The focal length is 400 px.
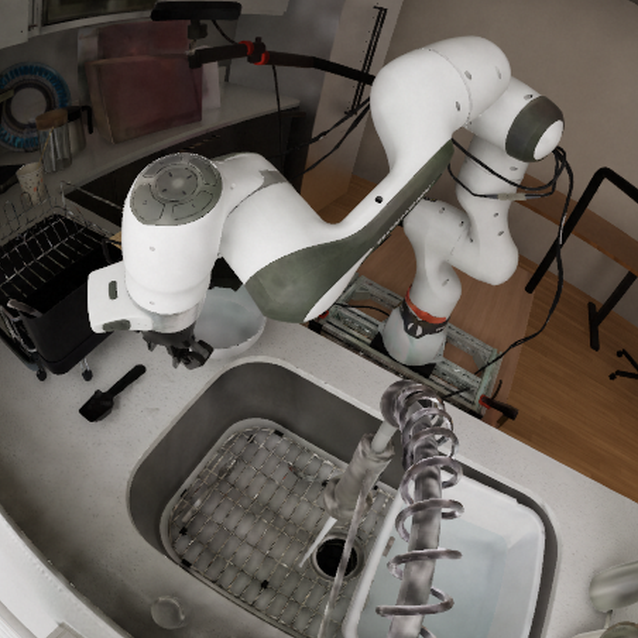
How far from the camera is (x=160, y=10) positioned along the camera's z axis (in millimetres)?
558

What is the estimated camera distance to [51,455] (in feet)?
1.678

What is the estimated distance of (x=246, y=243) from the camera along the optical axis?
333 mm

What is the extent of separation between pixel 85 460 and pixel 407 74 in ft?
2.212

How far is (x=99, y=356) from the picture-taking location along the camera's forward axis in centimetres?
66.2

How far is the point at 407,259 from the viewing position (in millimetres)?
1338

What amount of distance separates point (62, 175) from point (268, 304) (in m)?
1.251

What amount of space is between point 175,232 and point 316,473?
670 millimetres

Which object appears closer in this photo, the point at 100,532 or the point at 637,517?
the point at 100,532

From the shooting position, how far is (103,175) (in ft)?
4.105

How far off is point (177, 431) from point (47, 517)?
0.891ft

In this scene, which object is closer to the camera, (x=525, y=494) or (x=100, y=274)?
(x=100, y=274)

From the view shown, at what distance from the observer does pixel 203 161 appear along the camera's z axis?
28.1 cm

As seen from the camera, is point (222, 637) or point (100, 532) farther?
point (100, 532)

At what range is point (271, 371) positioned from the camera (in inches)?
30.03

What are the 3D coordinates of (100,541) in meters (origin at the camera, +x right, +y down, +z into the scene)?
(-0.321, 0.303, 0.441)

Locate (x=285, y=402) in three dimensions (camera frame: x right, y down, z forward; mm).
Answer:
(-71, 175, 813)
